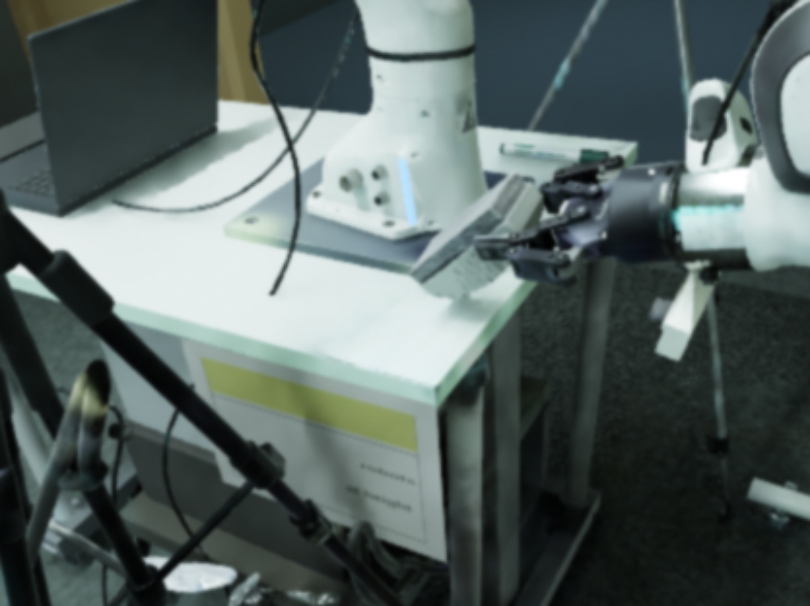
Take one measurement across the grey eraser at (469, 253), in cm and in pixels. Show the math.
True span: about 14.3 cm
Endpoints: (426, 291), (541, 192)
Apparent span = sqrt((541 - 426)^2 + (291 - 192)^2) = 152 px
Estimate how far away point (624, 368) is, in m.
1.849
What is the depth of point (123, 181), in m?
1.157
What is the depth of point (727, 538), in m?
1.440
